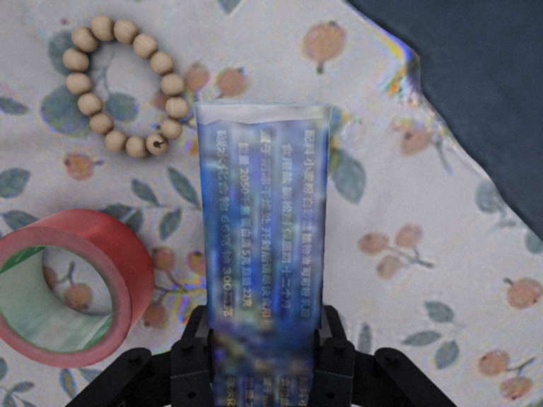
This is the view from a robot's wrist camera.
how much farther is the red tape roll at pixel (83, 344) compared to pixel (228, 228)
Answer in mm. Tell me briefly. I'd say 107 mm.
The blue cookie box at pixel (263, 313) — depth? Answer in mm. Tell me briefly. Somewhere near 147 mm.
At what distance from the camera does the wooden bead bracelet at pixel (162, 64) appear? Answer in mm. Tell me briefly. Roughly 220 mm.
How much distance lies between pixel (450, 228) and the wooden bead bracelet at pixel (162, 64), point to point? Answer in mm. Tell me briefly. roughly 221 mm
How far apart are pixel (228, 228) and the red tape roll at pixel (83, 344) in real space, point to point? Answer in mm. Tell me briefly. 178 mm or so.
